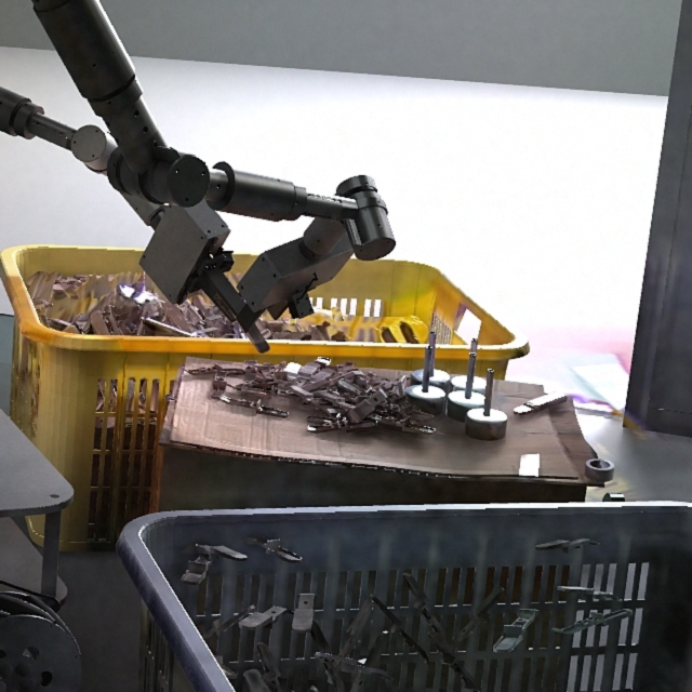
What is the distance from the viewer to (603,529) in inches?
103.36

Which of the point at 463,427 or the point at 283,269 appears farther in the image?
the point at 463,427

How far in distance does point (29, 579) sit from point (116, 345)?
525 millimetres

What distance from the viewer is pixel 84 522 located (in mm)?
3250

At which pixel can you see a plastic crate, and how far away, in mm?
(345, 542), 2513 mm

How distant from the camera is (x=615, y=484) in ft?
12.583

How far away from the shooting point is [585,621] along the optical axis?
2385 millimetres

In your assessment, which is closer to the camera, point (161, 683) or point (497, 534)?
point (161, 683)

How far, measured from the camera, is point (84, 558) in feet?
10.646

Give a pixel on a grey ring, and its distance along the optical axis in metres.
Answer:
(600, 471), 2.830 metres

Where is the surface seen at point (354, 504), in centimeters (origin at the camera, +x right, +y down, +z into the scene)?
(1.1, 21.5, 283.2)

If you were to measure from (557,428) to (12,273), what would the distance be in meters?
0.994

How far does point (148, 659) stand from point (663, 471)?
1.779 m

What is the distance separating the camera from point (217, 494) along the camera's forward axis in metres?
2.819

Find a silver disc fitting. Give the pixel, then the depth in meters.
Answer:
[435, 399], 3.016 meters

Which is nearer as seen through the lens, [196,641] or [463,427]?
[196,641]

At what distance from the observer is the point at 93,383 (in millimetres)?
3186

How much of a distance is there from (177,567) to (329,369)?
72.3 cm

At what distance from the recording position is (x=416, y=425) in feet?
9.661

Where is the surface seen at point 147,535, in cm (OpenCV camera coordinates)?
(-22.8, 21.9, 240.0)
